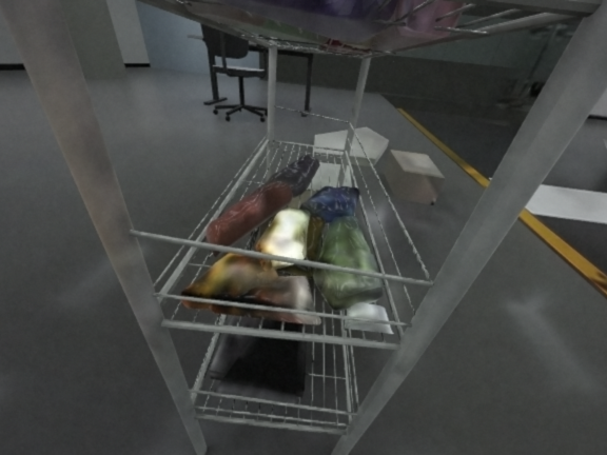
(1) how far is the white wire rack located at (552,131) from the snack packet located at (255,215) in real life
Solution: 30.8 centimeters
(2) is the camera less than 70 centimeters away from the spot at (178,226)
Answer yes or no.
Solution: no
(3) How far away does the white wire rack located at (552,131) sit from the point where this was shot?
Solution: 11.6 centimeters
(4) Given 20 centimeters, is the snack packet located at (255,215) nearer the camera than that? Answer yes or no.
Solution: no
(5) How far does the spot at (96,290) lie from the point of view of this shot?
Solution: 75.3 centimeters
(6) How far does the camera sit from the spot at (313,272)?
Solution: 29.3 centimeters
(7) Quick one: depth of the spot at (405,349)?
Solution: 23.2 centimeters
